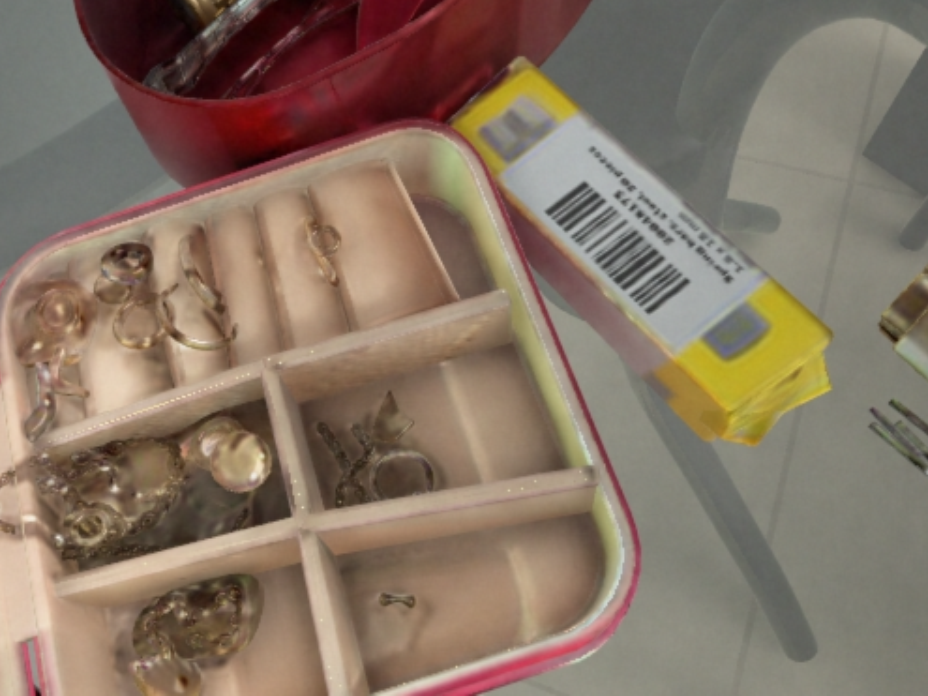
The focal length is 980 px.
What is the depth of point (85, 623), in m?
0.19
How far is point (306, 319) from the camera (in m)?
0.20
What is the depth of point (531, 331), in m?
0.19
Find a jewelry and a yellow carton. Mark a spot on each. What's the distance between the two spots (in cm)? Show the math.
Jewelry: pixel (184, 610), depth ≈ 18.9 cm
Yellow carton: pixel (540, 164), depth ≈ 20.4 cm
Offset across the image ≈ 11.3 cm
Depth offset = 20.4 − 18.9 = 1.5 cm
Distance = √(offset across the image² + depth offset²) = √(11.3² + 1.5²) = 11.4 cm
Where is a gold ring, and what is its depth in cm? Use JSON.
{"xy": [111, 293], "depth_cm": 20.4}
